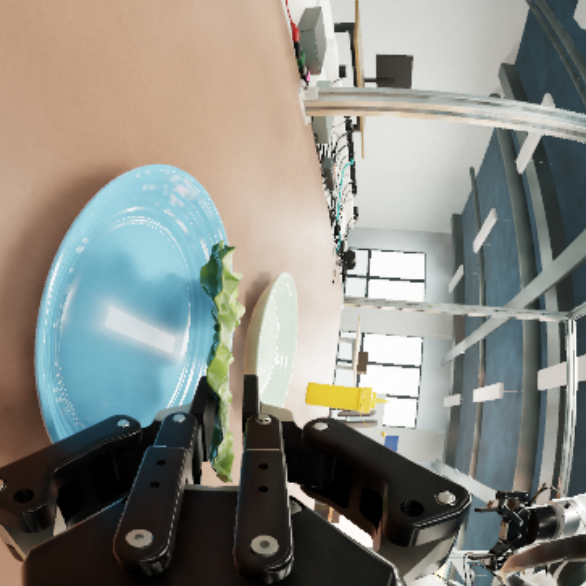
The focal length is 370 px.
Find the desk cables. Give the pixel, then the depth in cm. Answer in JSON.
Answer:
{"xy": [349, 138], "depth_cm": 117.9}

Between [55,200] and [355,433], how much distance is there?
157 millimetres

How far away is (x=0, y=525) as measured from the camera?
6.1 centimetres

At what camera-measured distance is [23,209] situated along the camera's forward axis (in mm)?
122

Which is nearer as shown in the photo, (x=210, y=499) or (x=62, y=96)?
(x=210, y=499)

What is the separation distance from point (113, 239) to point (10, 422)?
0.107m

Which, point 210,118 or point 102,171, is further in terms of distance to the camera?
point 210,118

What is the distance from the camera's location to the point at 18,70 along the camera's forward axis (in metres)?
0.101

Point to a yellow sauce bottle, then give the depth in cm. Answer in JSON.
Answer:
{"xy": [336, 394], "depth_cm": 87.2}

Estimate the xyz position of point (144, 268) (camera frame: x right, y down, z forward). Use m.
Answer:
(-0.090, -0.014, 0.211)

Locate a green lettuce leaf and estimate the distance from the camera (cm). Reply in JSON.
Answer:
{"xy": [215, 272], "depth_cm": 20.2}

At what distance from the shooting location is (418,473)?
0.087 metres

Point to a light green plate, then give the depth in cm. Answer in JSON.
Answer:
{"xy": [265, 347], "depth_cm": 48.9}

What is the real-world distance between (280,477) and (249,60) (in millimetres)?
399

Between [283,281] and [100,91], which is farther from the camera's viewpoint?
[283,281]

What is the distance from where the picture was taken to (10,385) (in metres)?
0.120

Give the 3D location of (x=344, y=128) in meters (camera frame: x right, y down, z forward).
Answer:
(0.172, -0.538, 1.116)

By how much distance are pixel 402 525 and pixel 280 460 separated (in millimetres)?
36

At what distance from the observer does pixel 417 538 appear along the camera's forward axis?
0.069m

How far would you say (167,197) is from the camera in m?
0.208

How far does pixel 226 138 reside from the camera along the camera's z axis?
12.46 inches
